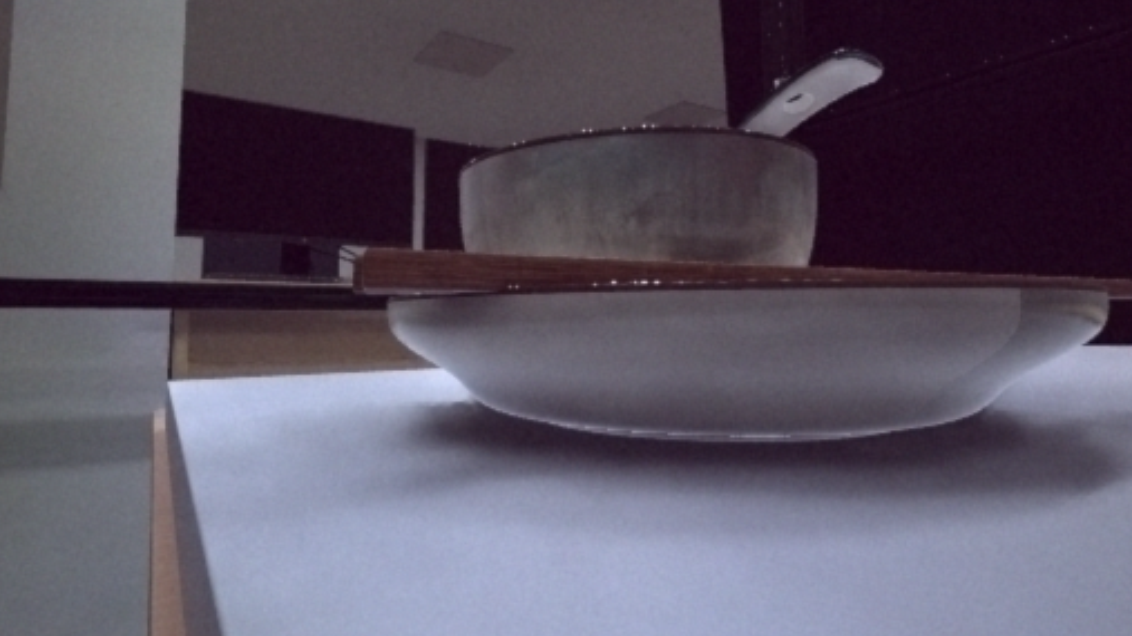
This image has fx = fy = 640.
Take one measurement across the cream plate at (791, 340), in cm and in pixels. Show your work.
Physical span: about 12.4 cm
Edge pixels: (428, 360), (1053, 360)
Apparent span = 1053 - 428 = 625 px
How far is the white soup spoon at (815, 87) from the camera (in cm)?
14.8
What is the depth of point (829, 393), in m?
0.11
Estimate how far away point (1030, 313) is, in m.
0.11
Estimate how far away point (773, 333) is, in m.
0.10
